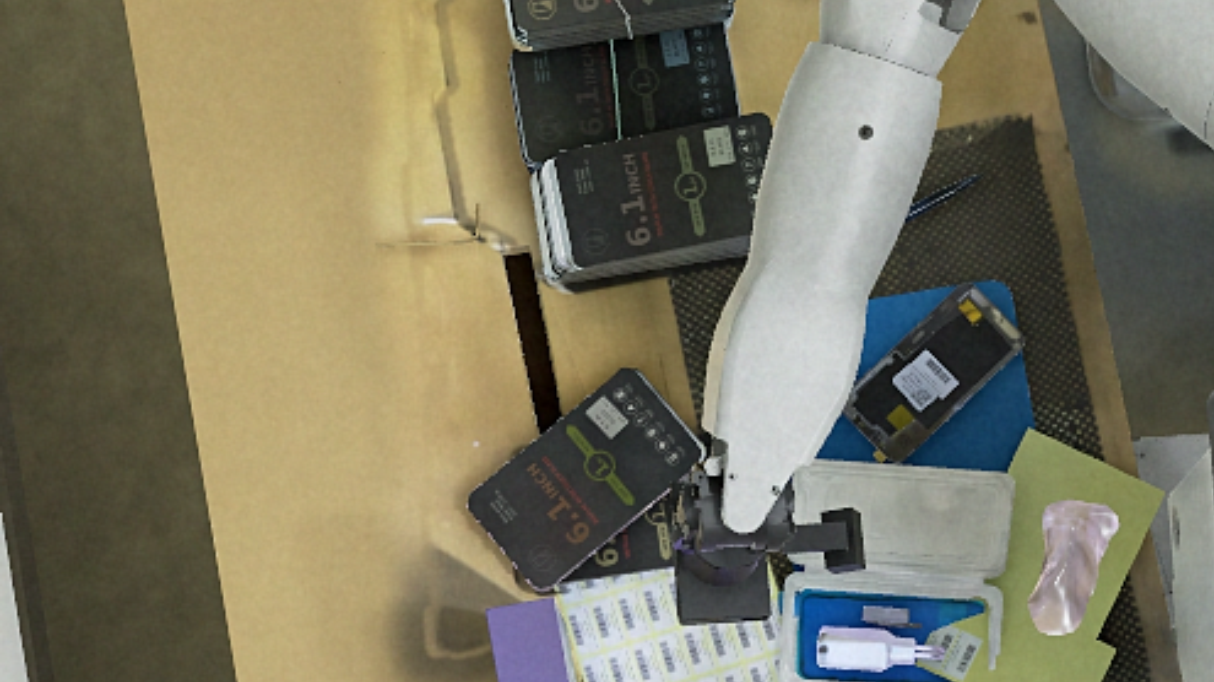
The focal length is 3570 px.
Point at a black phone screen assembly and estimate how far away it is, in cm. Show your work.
Position in the image: (881, 393)
Edges: (865, 436), (998, 309)
Size in the image = √((998 - 865)² + (436 - 309)²) = 184 px
Physical size ≈ 14.5 cm
Distance from the camera = focal length × physical size / size in the image = 3570 × 14.5 / 184 = 281.3 cm
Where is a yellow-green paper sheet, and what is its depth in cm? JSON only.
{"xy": [1048, 675], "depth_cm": 273.9}
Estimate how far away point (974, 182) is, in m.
2.809
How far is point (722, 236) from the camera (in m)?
2.711
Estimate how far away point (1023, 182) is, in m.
2.809
